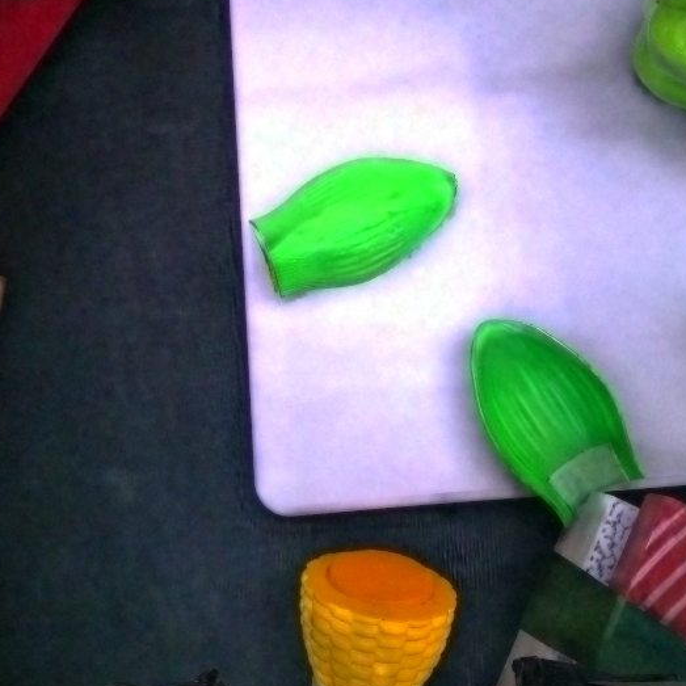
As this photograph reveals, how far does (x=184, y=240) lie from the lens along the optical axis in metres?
0.194

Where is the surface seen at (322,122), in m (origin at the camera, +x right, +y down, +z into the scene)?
(-0.006, -0.066, 0.190)

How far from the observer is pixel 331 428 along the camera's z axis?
17.6cm

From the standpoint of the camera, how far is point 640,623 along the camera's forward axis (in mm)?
138

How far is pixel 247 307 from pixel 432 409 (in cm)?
6.1

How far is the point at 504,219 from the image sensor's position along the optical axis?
184 millimetres

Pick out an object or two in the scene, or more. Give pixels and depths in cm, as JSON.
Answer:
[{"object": "yellow corn cob", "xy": [404, 626], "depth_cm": 14.0}, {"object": "husk leaf", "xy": [319, 245], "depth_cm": 17.5}]

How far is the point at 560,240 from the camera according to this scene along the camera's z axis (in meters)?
0.182

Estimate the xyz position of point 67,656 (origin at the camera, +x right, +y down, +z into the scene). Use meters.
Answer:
(-0.077, 0.088, 0.177)

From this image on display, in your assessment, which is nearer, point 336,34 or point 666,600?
point 666,600

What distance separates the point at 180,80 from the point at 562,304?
0.137 meters

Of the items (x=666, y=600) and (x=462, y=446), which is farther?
(x=462, y=446)

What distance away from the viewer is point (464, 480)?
0.567ft

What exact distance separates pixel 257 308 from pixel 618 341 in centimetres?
10.3

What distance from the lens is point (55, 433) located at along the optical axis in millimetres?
187

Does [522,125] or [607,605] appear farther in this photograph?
[522,125]

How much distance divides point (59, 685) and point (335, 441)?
4.05 inches

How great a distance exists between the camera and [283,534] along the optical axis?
0.591ft
